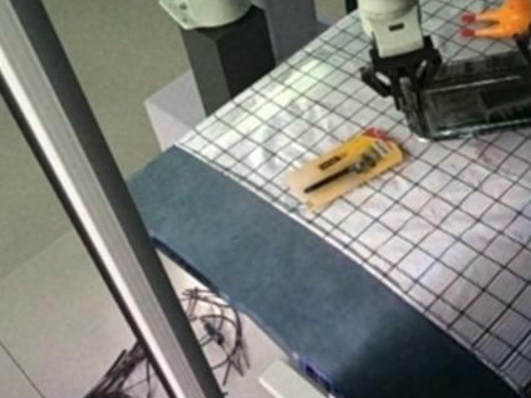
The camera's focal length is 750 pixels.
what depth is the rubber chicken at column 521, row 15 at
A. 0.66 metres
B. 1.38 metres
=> B.
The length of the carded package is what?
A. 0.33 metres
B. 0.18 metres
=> B.
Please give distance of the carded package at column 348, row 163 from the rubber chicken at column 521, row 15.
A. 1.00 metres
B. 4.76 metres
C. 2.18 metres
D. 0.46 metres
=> D.
